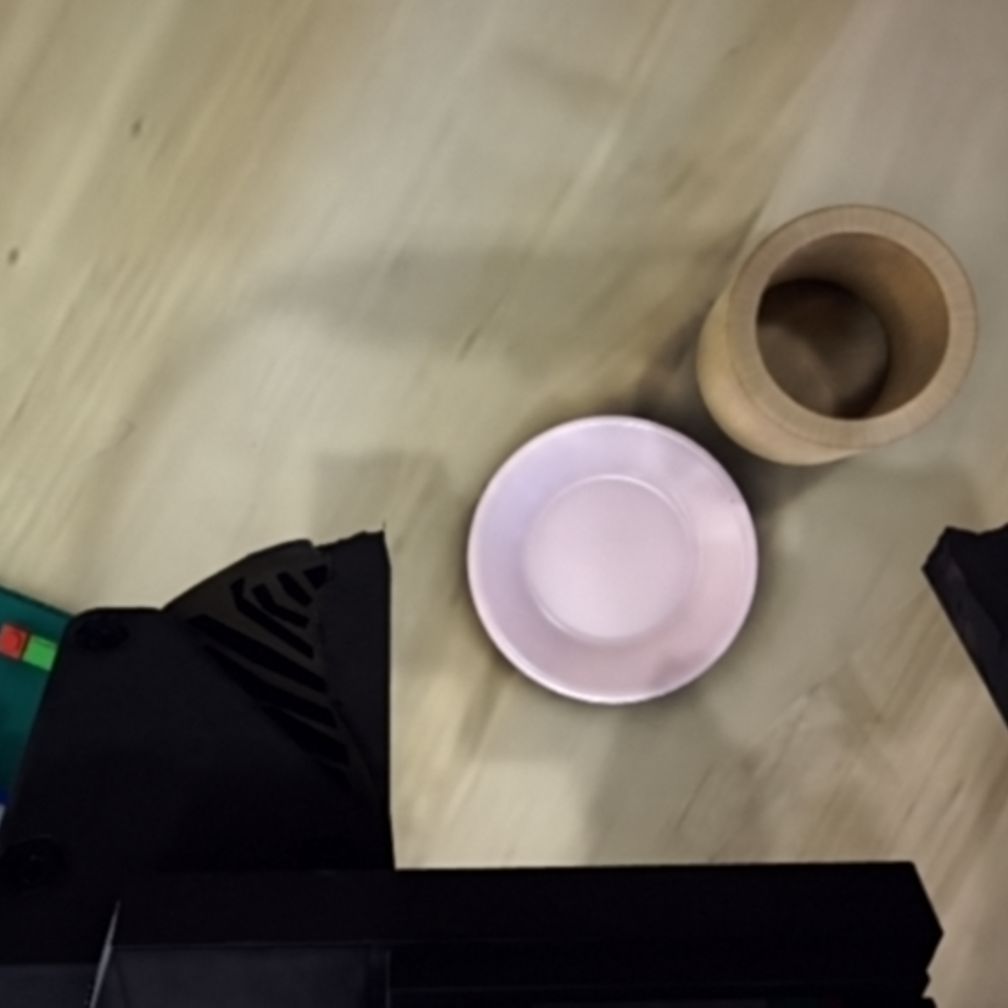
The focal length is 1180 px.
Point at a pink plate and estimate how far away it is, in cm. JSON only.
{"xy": [611, 567], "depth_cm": 33.5}
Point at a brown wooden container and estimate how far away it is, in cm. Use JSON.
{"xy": [826, 382], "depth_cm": 32.7}
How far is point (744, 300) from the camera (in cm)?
28.1
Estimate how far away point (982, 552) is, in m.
0.201
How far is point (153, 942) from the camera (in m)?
0.098
